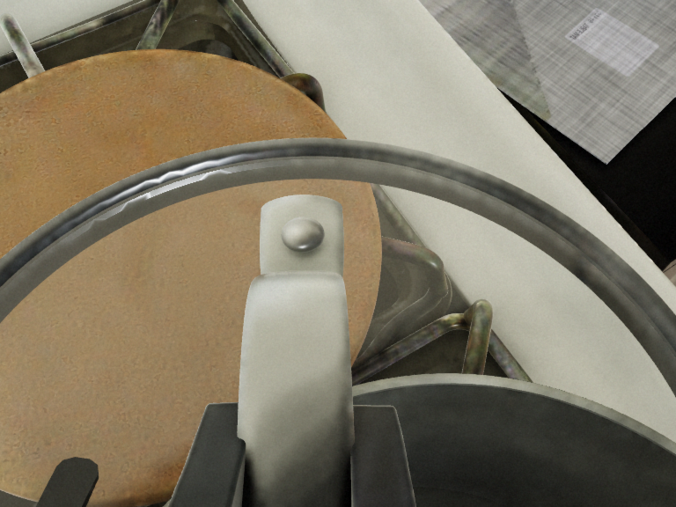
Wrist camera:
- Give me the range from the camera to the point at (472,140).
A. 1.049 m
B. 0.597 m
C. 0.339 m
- C. 0.339 m
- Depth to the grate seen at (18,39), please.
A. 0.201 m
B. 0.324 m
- B. 0.324 m
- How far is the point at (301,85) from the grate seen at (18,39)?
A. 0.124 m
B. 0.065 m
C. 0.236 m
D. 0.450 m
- A. 0.124 m
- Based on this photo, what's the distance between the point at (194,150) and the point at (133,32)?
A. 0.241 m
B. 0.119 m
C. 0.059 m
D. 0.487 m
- B. 0.119 m
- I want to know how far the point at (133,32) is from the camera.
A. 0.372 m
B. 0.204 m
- A. 0.372 m
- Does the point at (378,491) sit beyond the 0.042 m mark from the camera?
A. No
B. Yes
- B. Yes
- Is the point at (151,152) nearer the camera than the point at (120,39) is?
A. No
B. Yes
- B. Yes
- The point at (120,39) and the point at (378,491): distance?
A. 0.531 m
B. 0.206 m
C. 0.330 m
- C. 0.330 m
